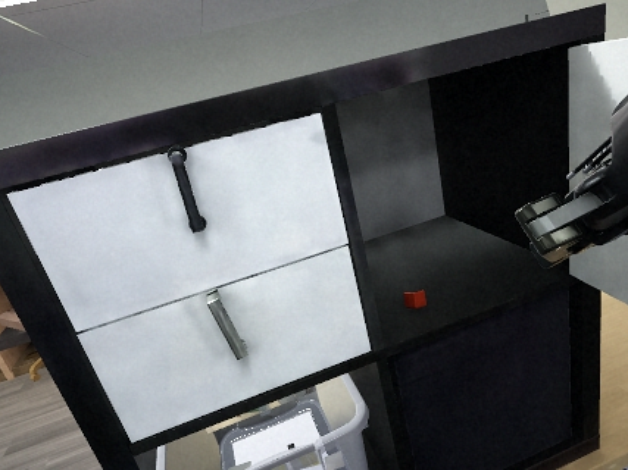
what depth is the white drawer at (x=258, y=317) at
It's roughly 518 millimetres from the lens.
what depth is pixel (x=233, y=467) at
It's roughly 877 millimetres from the lens.
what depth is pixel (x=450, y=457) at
It's roughly 696 millimetres from the lens.
